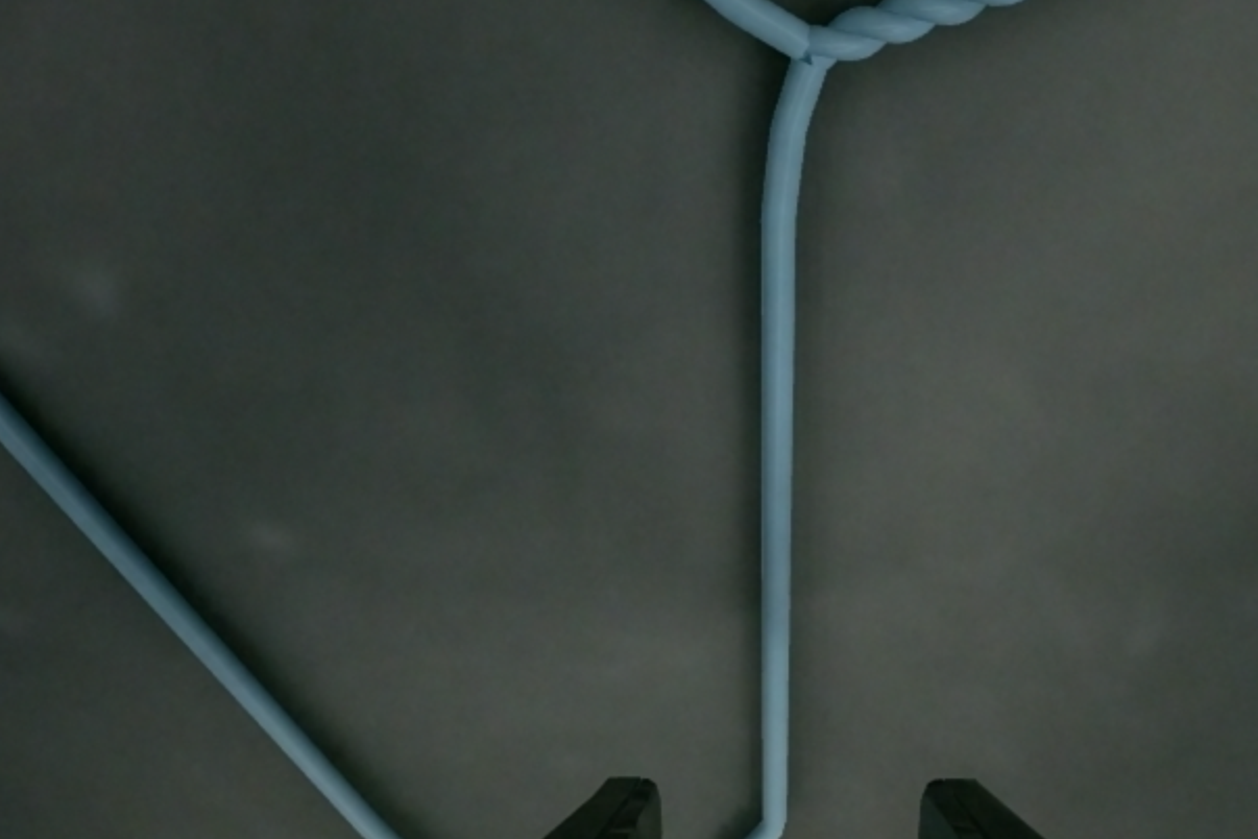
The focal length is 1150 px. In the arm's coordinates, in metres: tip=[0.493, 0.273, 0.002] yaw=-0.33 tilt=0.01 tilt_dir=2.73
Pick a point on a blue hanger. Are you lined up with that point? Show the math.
Blue hanger: at (839, 40)
Where the gripper would land: (792, 526)
Error right in the picture ~ 0.004 m
Error up in the picture ~ 0.071 m
Picture right, in the arm's axes = (cos(yaw), sin(yaw)) = (cos(-0.33), sin(-0.33)) = (0.946, -0.324)
Picture up, in the arm's axes = (-sin(yaw), cos(yaw)) = (0.324, 0.946)
Move = error right * picture right + error up * picture up = 0.004 * (0.946, -0.324) + 0.071 * (0.324, 0.946) = (0.027, 0.066) m
Goal = tip + move = (0.493, 0.273) + (0.027, 0.066) = (0.520, 0.339) m
Distance to move = sqrt(0.027**2 + 0.066**2) = 0.071 m
Lined up (within 0.02 m)? 0.071 >= 0.02, so no
